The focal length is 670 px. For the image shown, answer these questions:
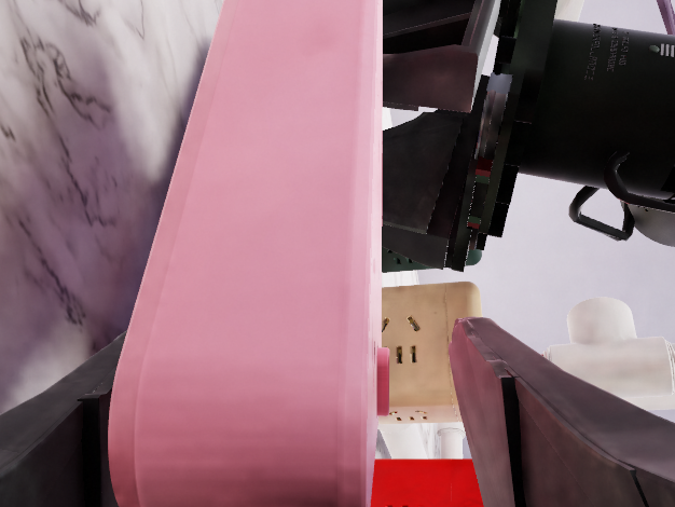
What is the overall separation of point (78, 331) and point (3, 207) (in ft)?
0.121

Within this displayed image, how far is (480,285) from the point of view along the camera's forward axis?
76.7 cm

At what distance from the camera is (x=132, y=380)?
7.8 cm

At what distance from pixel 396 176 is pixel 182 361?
20.3cm

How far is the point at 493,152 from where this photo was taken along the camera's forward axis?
225mm

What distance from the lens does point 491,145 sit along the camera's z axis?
22.2 centimetres

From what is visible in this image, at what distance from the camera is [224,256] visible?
88mm

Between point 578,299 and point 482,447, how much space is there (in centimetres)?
67.0

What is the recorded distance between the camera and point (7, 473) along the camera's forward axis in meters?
0.082

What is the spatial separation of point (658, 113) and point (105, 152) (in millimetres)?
173

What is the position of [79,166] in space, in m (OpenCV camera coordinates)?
(-0.067, -0.022, 0.174)

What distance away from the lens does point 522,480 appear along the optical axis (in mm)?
111

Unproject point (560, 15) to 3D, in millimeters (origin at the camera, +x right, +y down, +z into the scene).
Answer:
(94, -101, 289)

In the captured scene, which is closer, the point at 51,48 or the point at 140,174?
the point at 51,48

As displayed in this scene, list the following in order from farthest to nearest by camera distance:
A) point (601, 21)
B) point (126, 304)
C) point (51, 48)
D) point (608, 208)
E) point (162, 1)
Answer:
1. point (608, 208)
2. point (601, 21)
3. point (162, 1)
4. point (126, 304)
5. point (51, 48)

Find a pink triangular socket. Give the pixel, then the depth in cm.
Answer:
(267, 336), 8.0 cm

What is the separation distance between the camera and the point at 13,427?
0.314 feet

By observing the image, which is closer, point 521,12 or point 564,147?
point 564,147
